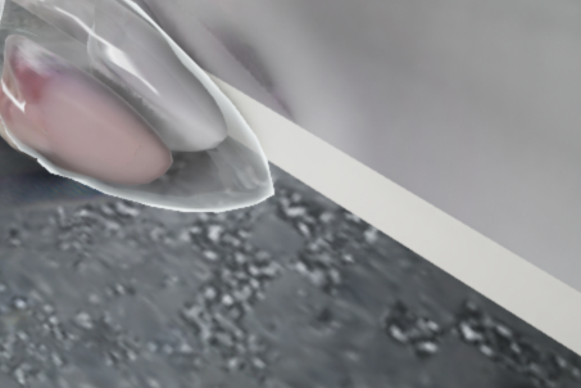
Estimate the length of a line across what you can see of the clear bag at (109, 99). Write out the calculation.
True span ~ 7.2 cm
Endpoints: (37, 161), (175, 43)
Span in pixels = sqrt((175 - 37)**2 + (161 - 43)**2) = 182 px
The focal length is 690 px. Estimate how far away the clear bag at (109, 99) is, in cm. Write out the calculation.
Distance from the camera = focal length * true span / span in pixels = 690 * 7.2 / 182 = 27.3 cm
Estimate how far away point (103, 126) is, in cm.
25.6
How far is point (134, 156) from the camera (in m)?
0.258
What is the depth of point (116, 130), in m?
0.256
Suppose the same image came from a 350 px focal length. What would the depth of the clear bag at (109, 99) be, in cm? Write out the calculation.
Distance from the camera = focal length * true span / span in pixels = 350 * 7.2 / 182 = 13.8 cm
